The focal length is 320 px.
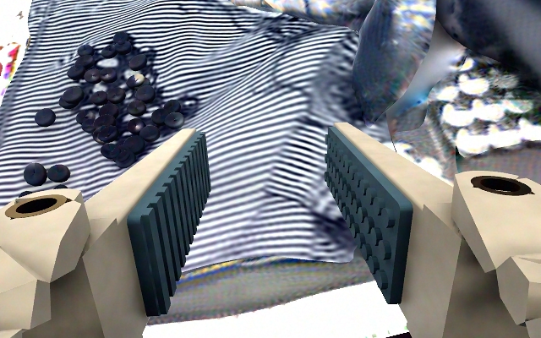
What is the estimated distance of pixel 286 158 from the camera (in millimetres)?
219

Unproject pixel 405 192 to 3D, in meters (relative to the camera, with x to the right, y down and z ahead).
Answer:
(0.021, 0.004, 0.050)

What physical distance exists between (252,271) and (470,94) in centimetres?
22.0

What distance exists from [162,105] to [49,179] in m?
0.097

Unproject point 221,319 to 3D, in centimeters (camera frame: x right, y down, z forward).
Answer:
(-3.0, 9.3, 19.8)

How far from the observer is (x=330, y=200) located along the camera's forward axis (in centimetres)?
20.8

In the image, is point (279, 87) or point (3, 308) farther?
point (279, 87)

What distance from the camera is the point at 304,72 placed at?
235mm

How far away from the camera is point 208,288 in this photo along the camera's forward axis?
0.673 feet

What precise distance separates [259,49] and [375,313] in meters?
0.211

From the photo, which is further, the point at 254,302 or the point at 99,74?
the point at 99,74

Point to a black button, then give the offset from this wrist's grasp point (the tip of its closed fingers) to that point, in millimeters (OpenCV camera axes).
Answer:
[46, 113], offset (-174, -40, 151)

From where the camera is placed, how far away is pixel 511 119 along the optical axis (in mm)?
247

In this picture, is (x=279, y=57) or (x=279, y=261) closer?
(x=279, y=261)

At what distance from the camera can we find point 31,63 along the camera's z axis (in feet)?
0.940

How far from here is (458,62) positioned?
0.918 ft

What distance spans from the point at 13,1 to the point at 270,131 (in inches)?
12.84

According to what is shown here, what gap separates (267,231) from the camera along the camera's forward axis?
20.7 cm
